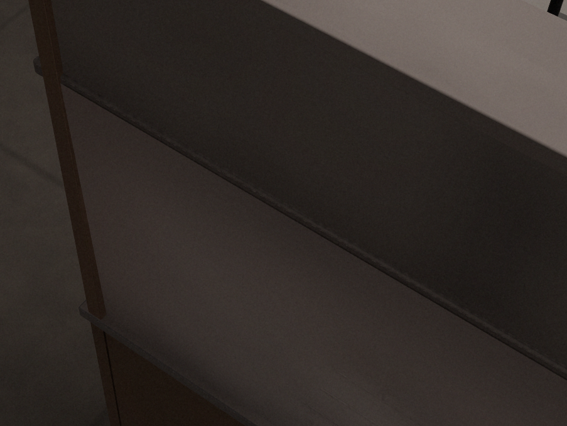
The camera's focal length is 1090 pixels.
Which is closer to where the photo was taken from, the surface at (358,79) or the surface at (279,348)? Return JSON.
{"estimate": "surface at (358,79)"}
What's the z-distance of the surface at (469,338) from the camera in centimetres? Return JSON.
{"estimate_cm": 59.6}
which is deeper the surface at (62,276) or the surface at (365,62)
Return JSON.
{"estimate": "surface at (62,276)"}
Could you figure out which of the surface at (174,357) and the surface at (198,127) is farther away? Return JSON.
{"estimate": "surface at (174,357)"}
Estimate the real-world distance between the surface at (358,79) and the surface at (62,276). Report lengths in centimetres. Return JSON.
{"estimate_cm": 110.1}
